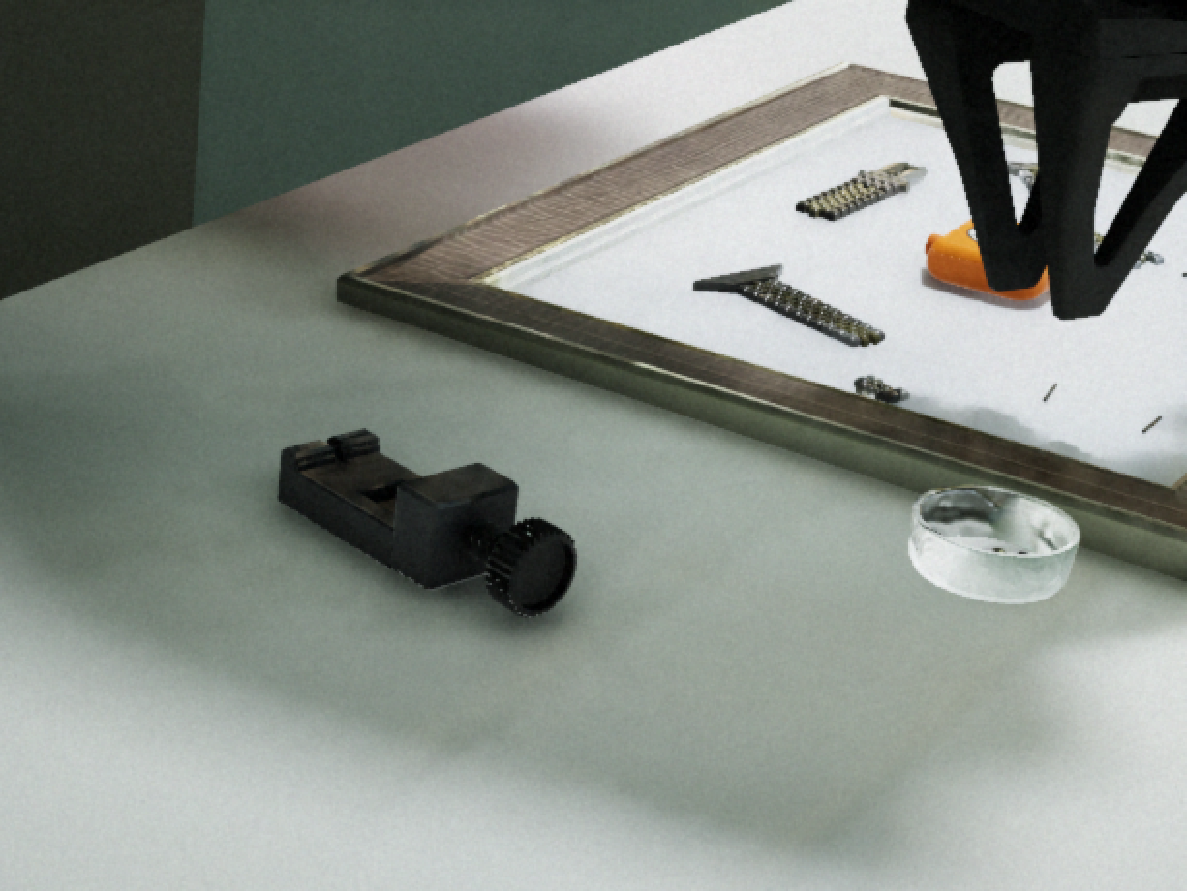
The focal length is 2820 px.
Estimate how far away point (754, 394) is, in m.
0.707
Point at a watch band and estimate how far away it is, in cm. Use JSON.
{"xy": [827, 316], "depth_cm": 76.8}
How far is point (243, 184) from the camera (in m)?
1.506
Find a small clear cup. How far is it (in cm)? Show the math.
Location: (1052, 539)
Edge pixels: (910, 528), (1074, 561)
Apparent size = √((1074 - 910)² + (561 - 528)²) = 167 px
Actual size ≈ 3.7 cm
Distance = focal length × actual size / apparent size = 2820 × 3.7 / 167 = 62.5 cm
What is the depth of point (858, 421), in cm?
69.6
